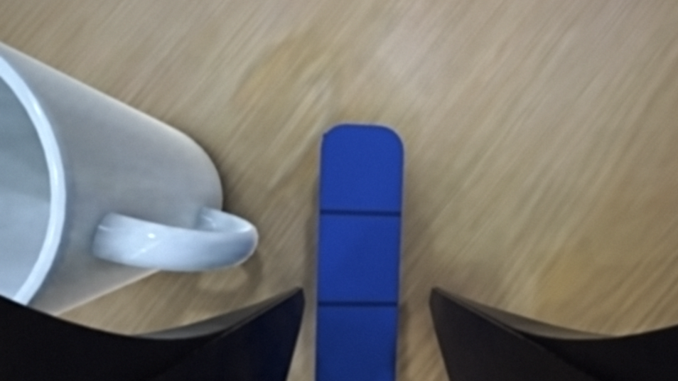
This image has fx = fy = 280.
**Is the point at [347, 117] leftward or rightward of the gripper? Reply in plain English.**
The point at [347, 117] lies to the gripper's left.

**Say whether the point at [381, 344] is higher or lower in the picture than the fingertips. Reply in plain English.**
The point at [381, 344] is lower in the picture.

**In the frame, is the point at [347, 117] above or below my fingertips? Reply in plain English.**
The point at [347, 117] appears above the fingertips in the frame.

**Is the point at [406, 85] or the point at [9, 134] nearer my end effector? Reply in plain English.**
Checking the point at [406, 85] against the point at [9, 134], the one nearer my gripper is the point at [406, 85].

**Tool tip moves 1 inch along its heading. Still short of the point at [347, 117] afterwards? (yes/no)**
yes

